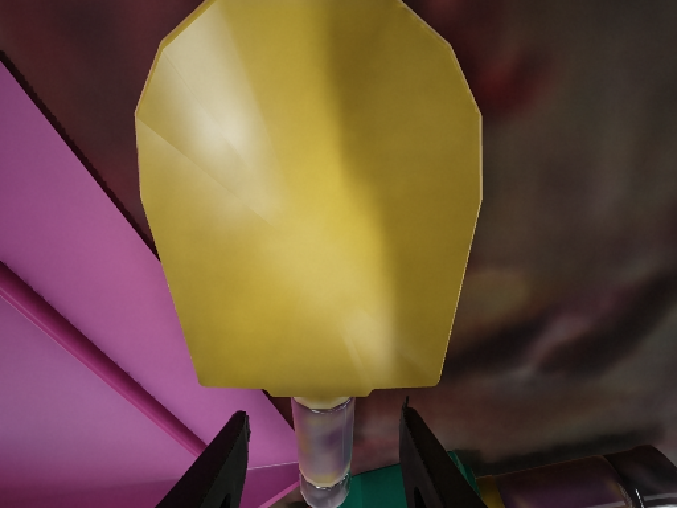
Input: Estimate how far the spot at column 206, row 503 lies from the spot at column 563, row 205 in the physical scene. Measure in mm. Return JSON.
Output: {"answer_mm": 109}
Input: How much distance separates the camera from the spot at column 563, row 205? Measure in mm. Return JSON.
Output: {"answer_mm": 74}
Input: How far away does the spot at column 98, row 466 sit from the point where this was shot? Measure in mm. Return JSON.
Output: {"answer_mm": 137}
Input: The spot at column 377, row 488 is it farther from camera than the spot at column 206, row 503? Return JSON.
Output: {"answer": true}
